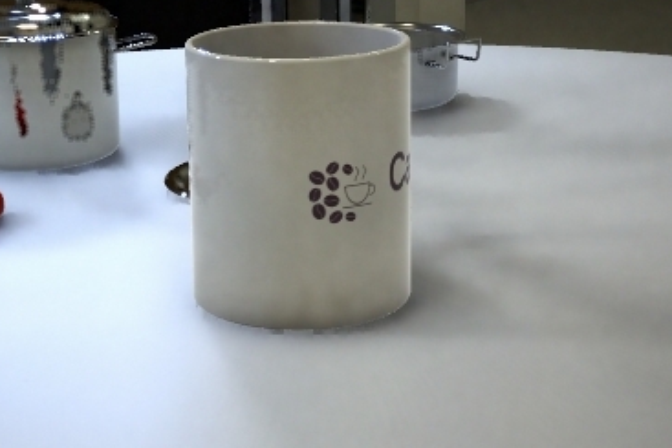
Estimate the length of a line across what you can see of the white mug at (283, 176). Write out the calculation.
Physical size ≈ 7.9 cm
Endpoints: (189, 176), (410, 176)
Size in pixels = 410 - 189 = 221 px
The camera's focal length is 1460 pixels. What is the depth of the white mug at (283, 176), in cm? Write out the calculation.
Depth = focal length * physical size / size in pixels = 1460 * 7.9 / 221 = 52.2 cm
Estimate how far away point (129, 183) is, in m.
0.707
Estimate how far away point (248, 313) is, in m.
0.514
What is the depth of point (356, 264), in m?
0.508
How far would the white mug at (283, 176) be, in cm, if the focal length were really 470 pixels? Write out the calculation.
Depth = focal length * physical size / size in pixels = 470 * 7.9 / 221 = 16.8 cm
